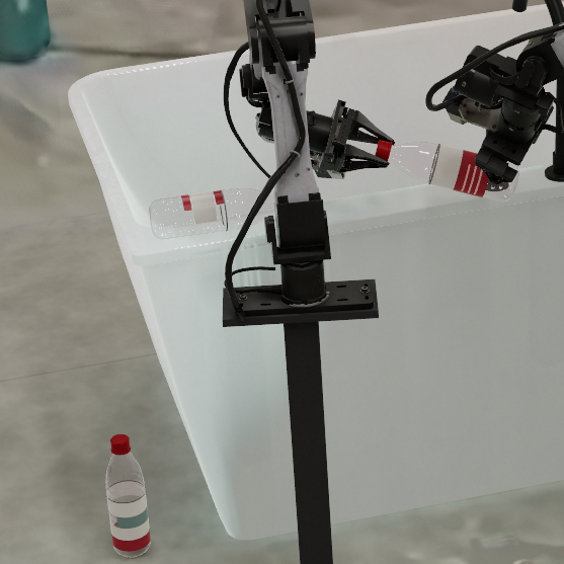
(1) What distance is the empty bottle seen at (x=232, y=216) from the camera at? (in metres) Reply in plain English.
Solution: Close to 3.19m.
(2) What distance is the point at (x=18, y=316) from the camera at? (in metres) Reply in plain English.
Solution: Close to 4.21m.
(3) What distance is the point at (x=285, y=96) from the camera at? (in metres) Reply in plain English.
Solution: Close to 2.92m.
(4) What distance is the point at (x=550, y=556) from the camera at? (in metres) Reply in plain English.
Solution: Close to 3.39m.
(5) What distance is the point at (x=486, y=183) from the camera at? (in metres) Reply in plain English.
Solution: Close to 3.17m.
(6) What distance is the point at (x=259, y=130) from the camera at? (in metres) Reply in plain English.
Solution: Close to 3.17m.
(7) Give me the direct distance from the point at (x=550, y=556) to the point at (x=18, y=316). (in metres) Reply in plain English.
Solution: The distance is about 1.32m.
